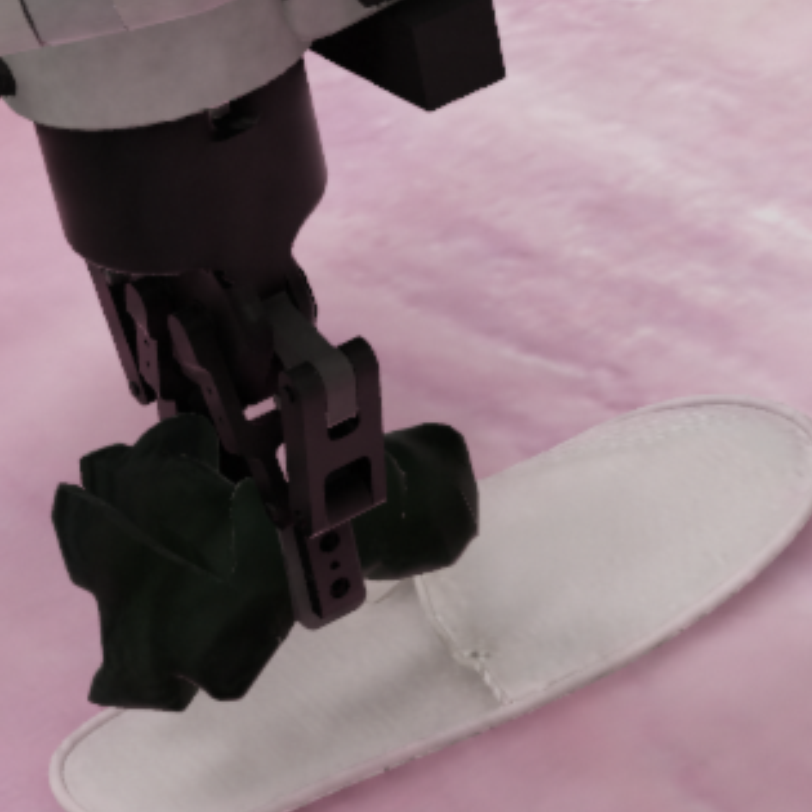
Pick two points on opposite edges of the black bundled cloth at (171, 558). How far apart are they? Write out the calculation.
Real size ≈ 7.8 cm
Edge pixels: (145, 431), (198, 689)
Apparent size = √((198 − 145)² + (689 − 431)²) = 263 px
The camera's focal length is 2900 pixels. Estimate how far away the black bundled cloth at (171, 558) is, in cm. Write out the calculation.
Depth = focal length × real size / apparent size = 2900 × 7.8 / 263 = 86.0 cm
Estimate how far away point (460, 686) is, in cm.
89.2
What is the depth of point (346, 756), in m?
0.872
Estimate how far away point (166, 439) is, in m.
0.848
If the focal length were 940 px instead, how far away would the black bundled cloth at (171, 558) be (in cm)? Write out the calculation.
Depth = focal length × real size / apparent size = 940 × 7.8 / 263 = 27.9 cm
